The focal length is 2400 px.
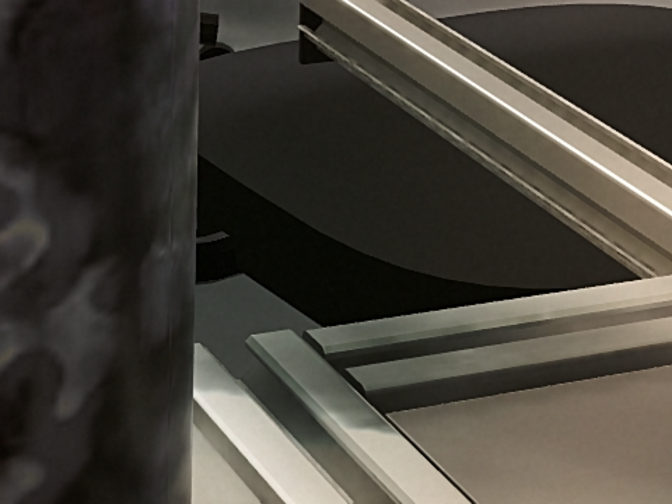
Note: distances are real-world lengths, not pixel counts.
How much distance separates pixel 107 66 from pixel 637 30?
139.7 centimetres

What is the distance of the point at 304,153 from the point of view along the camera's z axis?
4.697 feet

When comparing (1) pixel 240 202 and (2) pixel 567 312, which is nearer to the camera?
(2) pixel 567 312

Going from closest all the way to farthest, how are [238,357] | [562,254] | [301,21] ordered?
[301,21]
[562,254]
[238,357]

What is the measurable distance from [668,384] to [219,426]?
0.090 metres

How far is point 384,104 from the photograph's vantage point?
1.520 m

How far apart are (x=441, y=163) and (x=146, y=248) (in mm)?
1095

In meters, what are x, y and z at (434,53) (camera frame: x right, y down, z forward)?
(0.031, -0.062, 0.748)

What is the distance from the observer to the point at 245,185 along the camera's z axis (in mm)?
1379

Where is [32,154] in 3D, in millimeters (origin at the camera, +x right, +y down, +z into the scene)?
(-39, -13, 312)

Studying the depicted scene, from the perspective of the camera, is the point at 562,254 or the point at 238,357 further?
the point at 238,357

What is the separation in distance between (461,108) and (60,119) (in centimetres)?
42.4

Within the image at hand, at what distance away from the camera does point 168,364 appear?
1.133ft

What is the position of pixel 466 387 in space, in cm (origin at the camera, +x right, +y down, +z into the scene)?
(2.4, 2.5, 44.9)

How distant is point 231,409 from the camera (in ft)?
1.412

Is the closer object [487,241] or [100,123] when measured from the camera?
[100,123]

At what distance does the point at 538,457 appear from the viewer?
428mm

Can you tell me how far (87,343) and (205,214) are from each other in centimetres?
110.6

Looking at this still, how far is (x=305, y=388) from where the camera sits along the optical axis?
440 mm

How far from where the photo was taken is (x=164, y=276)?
339mm

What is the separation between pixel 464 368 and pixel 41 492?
0.445 feet

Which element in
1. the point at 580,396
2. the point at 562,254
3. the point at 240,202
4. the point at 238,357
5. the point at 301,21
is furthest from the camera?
the point at 238,357

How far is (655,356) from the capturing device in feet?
1.524
